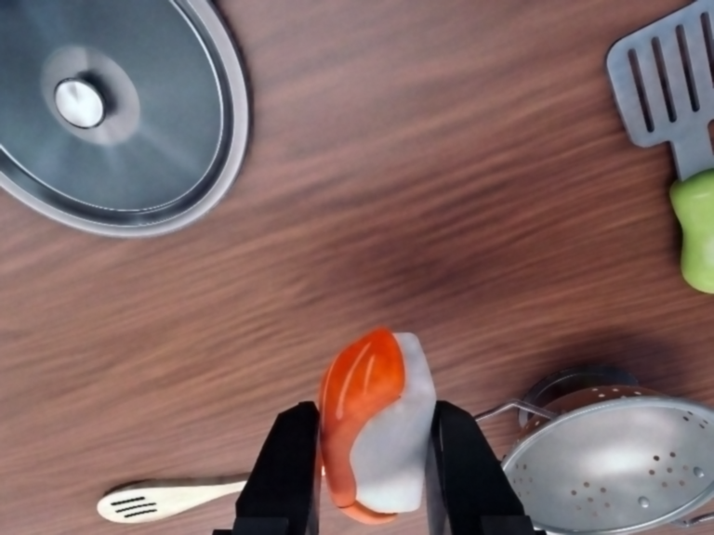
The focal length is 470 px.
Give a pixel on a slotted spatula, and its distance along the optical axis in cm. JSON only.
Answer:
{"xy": [696, 257], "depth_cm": 16.3}

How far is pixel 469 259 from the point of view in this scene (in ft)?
0.595

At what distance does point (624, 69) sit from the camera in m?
0.141

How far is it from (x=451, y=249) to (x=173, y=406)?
153 millimetres

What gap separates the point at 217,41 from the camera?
135 mm

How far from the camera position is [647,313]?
0.643ft

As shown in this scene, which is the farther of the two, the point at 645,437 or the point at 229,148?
the point at 645,437

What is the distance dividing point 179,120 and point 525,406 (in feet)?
0.518

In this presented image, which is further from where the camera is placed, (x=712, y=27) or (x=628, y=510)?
(x=628, y=510)

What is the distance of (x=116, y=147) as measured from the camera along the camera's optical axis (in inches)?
6.05

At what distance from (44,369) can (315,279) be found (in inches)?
5.32

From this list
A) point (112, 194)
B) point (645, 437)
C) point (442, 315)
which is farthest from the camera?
point (645, 437)

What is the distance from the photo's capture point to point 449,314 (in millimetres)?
196

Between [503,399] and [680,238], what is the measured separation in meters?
0.103

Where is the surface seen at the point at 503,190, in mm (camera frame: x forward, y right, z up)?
(166, 52, 27)

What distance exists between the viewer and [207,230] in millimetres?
174

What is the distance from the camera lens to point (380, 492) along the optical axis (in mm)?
130

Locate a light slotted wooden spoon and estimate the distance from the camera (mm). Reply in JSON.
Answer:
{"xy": [176, 490], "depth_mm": 254}

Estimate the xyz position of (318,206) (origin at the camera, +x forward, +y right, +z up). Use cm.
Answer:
(16.9, -1.4, 2.2)
